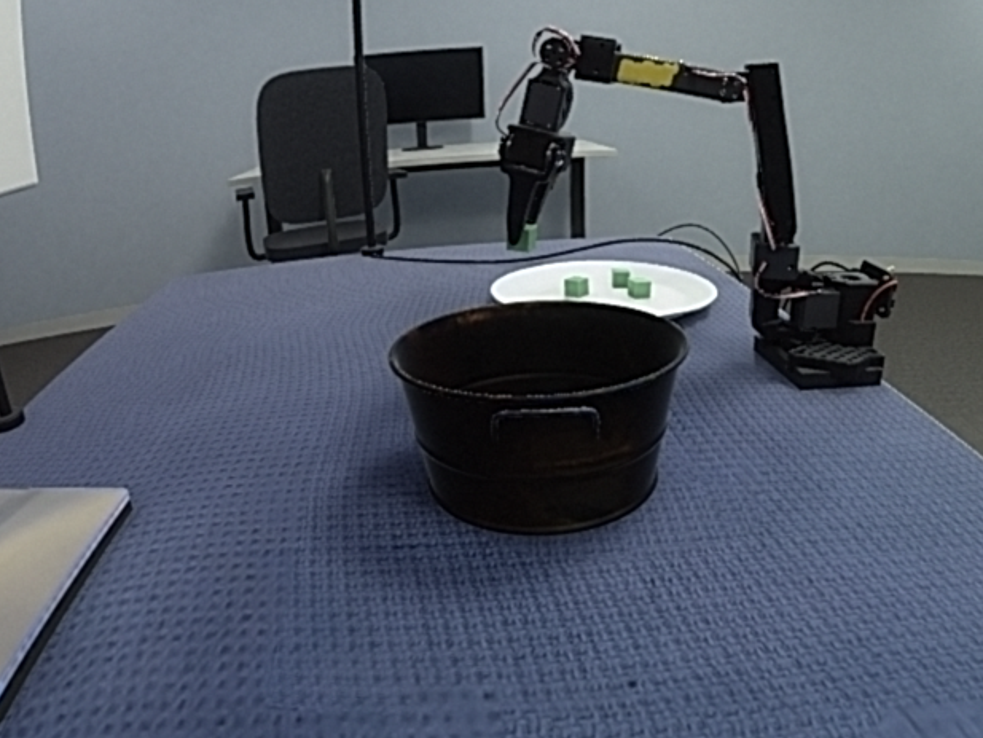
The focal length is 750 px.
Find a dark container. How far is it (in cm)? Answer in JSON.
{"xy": [516, 408], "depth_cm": 35.9}
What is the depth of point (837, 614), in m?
0.340
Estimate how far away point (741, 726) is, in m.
0.282
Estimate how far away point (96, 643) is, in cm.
31.9
